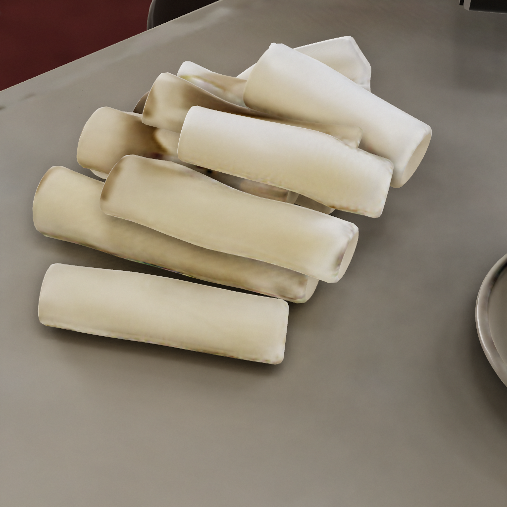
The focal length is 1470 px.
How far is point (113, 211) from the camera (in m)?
0.434
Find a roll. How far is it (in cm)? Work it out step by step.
Pixel: (137, 194)
Edge pixels: (106, 177), (350, 260)
Size in the image = √((350 − 106)² + (260 − 177)²) = 258 px
Actual size ≈ 7.6 cm
Distance = focal length × actual size ÷ size in the image = 1470 × 7.6 ÷ 258 = 43.3 cm
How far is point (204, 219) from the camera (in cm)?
42.9
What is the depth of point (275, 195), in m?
0.445
